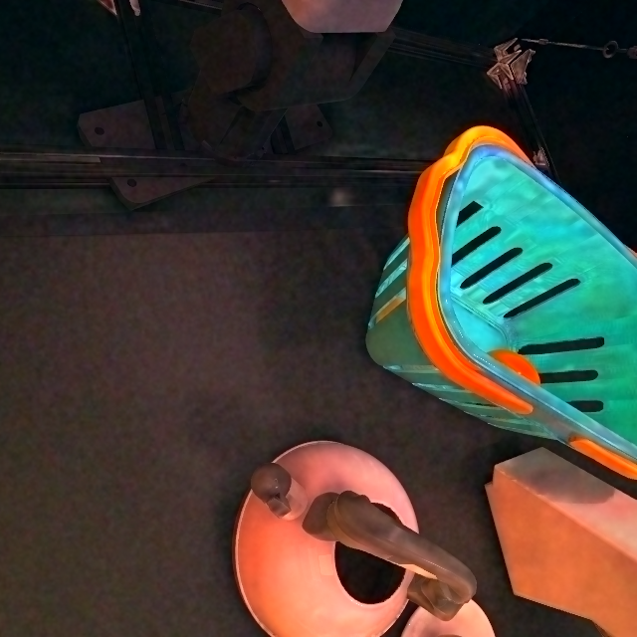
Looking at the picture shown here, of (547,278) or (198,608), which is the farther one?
(547,278)

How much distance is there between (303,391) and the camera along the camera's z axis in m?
0.341

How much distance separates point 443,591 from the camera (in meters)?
0.213

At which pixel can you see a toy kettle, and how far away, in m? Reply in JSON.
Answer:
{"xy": [345, 541], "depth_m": 0.215}

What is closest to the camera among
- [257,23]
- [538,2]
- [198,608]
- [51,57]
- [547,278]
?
[257,23]

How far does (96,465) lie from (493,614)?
0.332 metres

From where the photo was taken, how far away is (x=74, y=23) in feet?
1.086

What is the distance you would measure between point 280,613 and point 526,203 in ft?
1.092

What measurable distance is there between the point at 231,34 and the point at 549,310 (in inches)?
14.53

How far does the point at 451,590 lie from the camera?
21.5 centimetres

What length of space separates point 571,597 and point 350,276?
0.975ft

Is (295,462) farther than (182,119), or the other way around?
(182,119)

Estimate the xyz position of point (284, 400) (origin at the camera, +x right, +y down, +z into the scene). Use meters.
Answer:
(-0.025, 0.060, 0.331)

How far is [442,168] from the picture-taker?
0.919 feet

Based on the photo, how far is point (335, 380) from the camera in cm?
35.8

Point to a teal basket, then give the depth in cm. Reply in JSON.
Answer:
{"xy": [606, 309], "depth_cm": 41.3}

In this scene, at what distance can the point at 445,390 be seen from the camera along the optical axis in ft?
1.168

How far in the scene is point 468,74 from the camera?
1.904 feet

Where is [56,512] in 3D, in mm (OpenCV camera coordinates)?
(-143, 105, 247)
